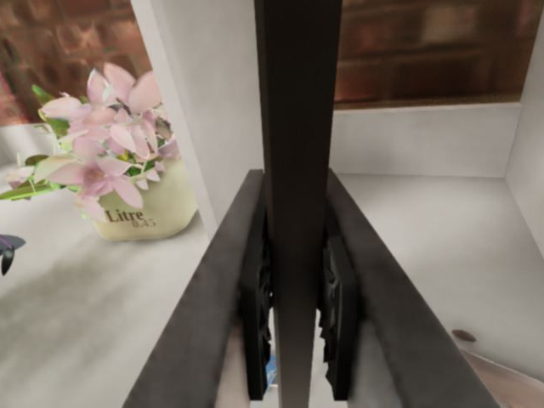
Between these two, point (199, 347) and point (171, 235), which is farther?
point (171, 235)

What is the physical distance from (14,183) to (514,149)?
0.514 metres

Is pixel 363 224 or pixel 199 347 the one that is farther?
pixel 363 224

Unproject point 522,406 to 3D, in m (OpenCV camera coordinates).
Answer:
(0.127, 0.103, 0.157)

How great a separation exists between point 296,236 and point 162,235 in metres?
0.327

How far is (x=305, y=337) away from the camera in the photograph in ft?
0.230

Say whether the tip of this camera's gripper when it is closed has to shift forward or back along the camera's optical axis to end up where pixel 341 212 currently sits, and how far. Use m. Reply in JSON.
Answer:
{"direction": "back", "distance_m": 0.033}

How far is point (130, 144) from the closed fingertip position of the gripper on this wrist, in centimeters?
20.3

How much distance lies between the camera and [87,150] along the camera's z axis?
239mm

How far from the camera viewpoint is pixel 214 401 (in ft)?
0.084

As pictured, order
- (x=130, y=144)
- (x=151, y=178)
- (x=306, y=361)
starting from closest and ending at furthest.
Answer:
(x=306, y=361)
(x=130, y=144)
(x=151, y=178)

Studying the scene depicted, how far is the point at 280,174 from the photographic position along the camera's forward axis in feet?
0.145

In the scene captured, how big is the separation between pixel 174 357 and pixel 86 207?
10.56 inches

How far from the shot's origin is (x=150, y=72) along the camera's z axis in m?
0.263

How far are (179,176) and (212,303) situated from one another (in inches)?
13.17

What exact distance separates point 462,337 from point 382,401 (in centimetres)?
21.9

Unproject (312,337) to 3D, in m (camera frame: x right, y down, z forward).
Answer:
(0.009, 0.030, 0.070)

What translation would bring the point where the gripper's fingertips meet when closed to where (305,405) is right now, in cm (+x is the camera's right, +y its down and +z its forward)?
(0.5, 5.9, 0.2)

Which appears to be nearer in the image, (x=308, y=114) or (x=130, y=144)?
(x=308, y=114)

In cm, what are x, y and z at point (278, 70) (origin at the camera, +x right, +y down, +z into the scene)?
(0.1, -1.5, 3.6)

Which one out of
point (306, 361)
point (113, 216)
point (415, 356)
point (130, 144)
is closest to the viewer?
point (415, 356)

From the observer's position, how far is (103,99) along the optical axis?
0.843ft

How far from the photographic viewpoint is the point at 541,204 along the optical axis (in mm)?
262

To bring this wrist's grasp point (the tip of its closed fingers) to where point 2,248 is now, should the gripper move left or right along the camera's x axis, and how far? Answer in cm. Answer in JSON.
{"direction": "left", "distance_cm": 27.2}

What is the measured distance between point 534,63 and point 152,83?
356 millimetres

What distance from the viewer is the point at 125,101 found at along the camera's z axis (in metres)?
0.274

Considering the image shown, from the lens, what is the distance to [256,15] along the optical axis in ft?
0.109
